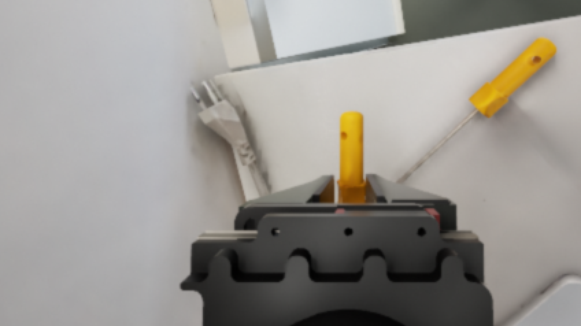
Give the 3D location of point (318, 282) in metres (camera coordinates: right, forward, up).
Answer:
(0.009, 0.091, -0.029)

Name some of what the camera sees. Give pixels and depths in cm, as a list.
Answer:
- grey power cord (236, 136): 26.9 cm
- yellow screwdriver (348, 181): 18.0 cm

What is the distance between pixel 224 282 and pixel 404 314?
1.85 inches

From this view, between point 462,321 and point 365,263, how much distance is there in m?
0.029

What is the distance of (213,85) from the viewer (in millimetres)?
272

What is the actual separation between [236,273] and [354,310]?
0.032m

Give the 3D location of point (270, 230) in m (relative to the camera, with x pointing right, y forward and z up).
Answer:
(-0.003, 0.098, -0.017)

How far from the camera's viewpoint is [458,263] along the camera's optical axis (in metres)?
0.084

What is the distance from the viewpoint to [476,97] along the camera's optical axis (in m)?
0.184

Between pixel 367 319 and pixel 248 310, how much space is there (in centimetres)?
3.0

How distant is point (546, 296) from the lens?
0.218m

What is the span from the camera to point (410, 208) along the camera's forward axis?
0.103 m

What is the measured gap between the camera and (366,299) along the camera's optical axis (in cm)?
8.9

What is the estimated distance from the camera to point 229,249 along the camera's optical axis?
0.100 m

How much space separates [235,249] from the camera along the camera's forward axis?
0.330 ft
